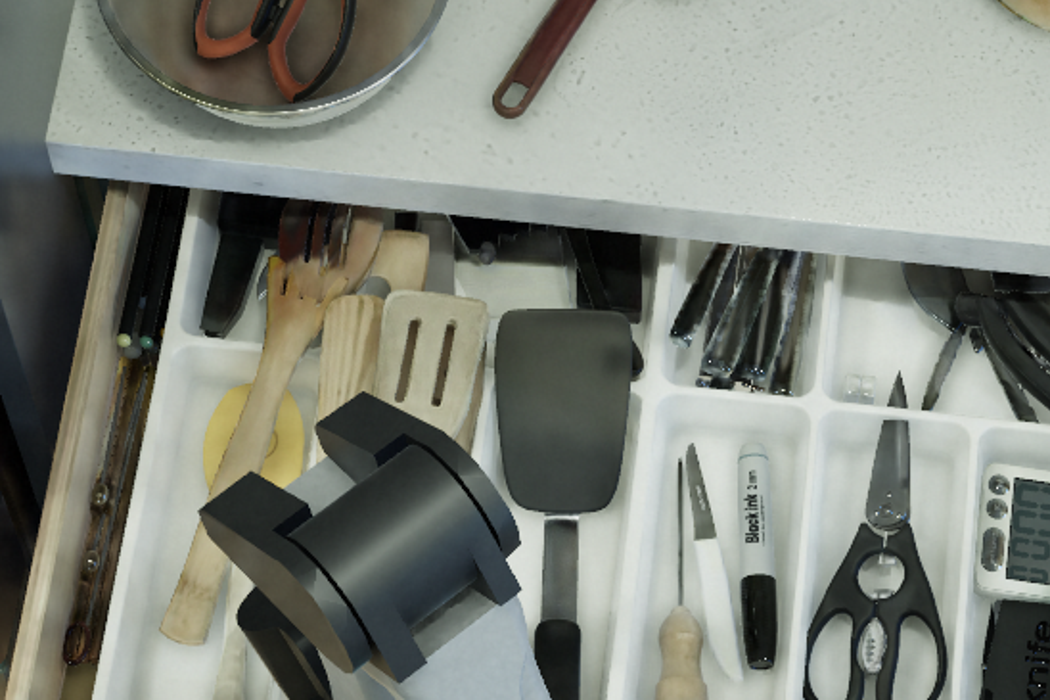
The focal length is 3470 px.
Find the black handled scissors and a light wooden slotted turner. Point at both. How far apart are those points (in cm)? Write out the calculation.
Black handled scissors: at (891, 451), depth ~ 198.4 cm
Light wooden slotted turner: at (453, 307), depth ~ 198.7 cm
Offset in the image plane ~ 26.4 cm
Depth offset = 198.7 - 198.4 = 0.3 cm
Straight-line distance = sqrt(offset in the image plane**2 + depth offset**2) = sqrt(26.4**2 + 0.3**2) = 26.4 cm
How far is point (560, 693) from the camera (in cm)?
193.6
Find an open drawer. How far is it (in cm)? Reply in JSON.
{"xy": [62, 576], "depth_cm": 192.6}
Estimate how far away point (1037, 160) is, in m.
1.936
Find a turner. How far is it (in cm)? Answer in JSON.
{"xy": [543, 376], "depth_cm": 199.0}
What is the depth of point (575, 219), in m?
1.947
